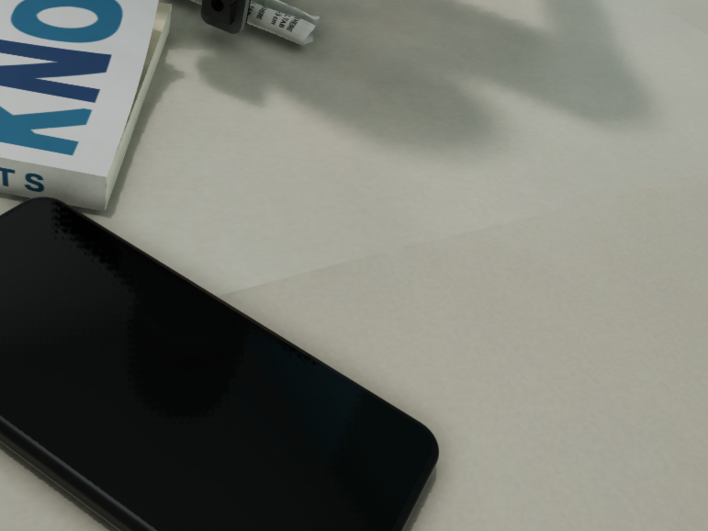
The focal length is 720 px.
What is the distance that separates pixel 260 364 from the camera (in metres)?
0.204

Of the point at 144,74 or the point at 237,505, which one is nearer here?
the point at 237,505

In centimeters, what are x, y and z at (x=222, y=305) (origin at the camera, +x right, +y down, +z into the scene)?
(-4.0, 1.2, 21.6)

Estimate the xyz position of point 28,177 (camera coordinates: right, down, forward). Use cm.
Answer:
(-10.8, -2.9, 23.1)

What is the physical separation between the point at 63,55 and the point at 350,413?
0.591ft

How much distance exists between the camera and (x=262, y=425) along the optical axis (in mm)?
189

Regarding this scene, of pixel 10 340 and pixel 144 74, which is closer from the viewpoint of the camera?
pixel 10 340

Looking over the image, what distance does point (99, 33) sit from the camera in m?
0.279

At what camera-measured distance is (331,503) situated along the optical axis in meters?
0.179

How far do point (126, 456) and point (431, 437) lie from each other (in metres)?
0.083

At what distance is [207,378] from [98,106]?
12.2 centimetres

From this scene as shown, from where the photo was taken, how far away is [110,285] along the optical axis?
20.9 centimetres

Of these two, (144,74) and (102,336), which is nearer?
(102,336)

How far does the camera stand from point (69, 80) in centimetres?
26.3

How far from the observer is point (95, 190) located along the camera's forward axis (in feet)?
0.774

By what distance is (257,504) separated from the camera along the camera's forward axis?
0.569ft

